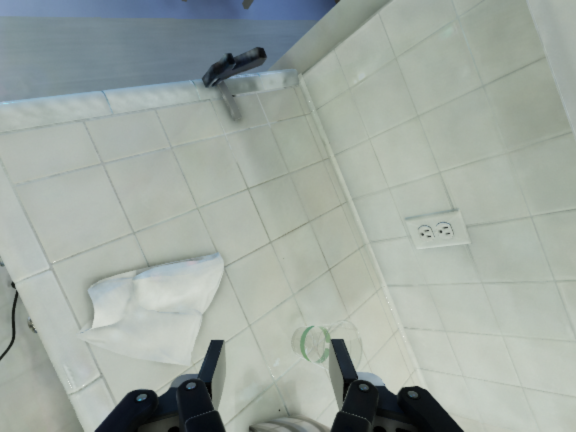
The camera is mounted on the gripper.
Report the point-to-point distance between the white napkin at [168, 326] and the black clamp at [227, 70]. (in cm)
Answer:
about 43.1 cm
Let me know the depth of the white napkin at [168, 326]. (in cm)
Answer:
about 49.9 cm
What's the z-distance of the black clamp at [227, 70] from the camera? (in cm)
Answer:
about 58.1 cm
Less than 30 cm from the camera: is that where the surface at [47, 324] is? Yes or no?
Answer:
no
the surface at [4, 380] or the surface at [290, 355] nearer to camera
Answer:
the surface at [290, 355]
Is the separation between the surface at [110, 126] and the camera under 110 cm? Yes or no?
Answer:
yes
